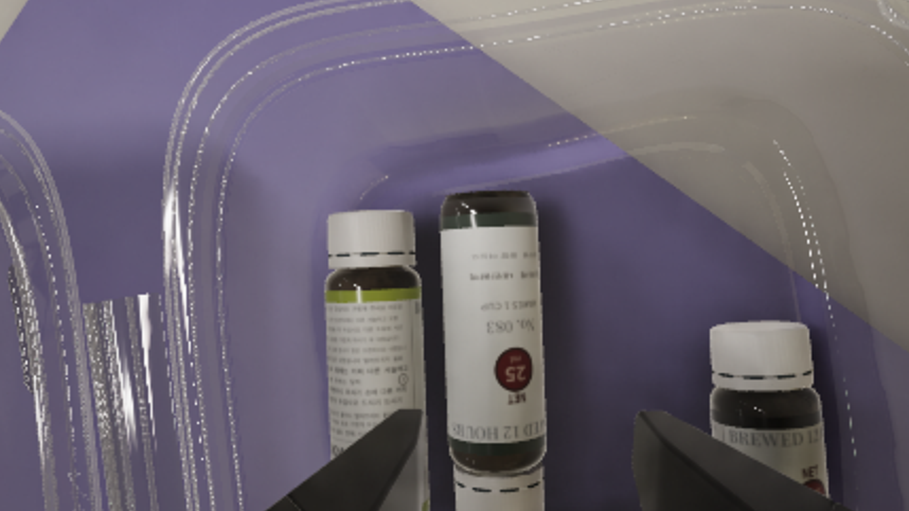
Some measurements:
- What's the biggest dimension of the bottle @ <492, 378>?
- 65 millimetres
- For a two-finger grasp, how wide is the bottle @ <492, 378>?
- 23 millimetres
